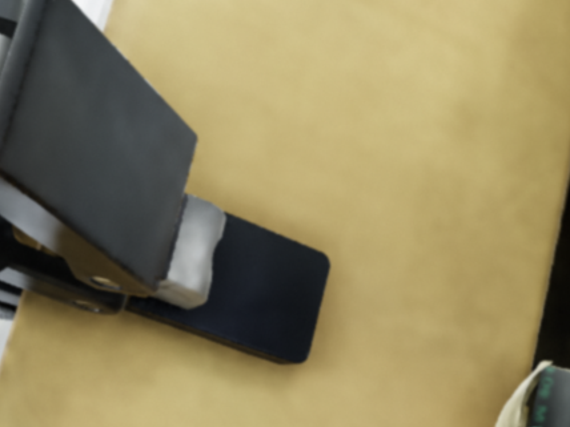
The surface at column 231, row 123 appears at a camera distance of 27 cm.
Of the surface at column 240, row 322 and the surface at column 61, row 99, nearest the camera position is the surface at column 61, row 99.
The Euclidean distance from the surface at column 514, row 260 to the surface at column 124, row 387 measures 9 cm.
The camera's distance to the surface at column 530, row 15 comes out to 31 cm.
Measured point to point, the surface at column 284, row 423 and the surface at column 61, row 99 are 10 cm apart.
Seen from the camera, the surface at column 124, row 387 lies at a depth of 25 cm.
